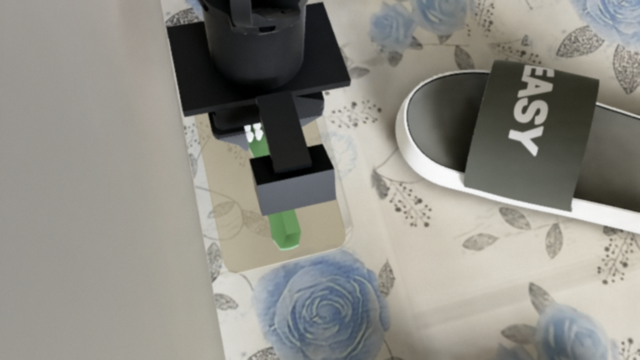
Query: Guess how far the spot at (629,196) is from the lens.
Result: 44.3 centimeters
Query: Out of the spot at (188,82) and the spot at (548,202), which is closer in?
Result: the spot at (188,82)
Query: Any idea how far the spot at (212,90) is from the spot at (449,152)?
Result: 21.5 centimeters
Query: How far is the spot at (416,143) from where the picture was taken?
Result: 45.0 centimeters
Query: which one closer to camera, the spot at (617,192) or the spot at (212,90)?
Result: the spot at (212,90)
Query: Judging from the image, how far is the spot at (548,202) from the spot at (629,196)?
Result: 6.6 centimeters
